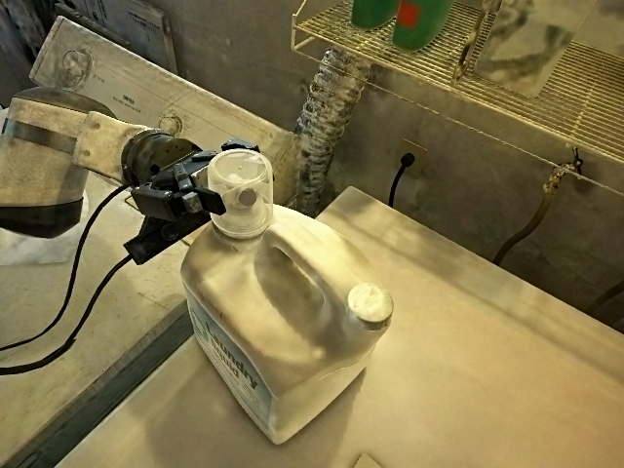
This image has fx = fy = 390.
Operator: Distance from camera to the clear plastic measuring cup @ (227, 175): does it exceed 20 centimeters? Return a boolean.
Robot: True
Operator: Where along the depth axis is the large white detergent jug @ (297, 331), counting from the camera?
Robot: 33.6 centimeters.
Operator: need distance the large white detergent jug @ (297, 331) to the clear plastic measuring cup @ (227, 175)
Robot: 15.3 centimeters.
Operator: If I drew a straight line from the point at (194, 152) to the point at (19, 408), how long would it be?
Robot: 42.9 centimeters.
